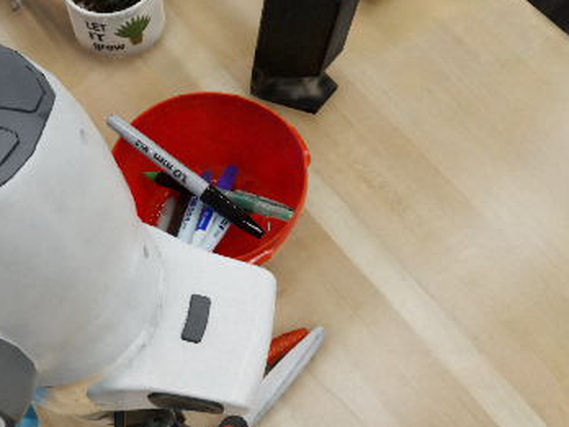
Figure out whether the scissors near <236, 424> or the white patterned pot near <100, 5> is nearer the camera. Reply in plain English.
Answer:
Pretty sure it's the scissors.
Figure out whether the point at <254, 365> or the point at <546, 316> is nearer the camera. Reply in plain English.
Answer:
Pretty sure it's the point at <254, 365>.
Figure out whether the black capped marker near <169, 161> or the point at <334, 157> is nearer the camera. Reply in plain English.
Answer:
Pretty sure it's the black capped marker near <169, 161>.
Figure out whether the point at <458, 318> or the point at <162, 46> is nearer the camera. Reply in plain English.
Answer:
Pretty sure it's the point at <458, 318>.
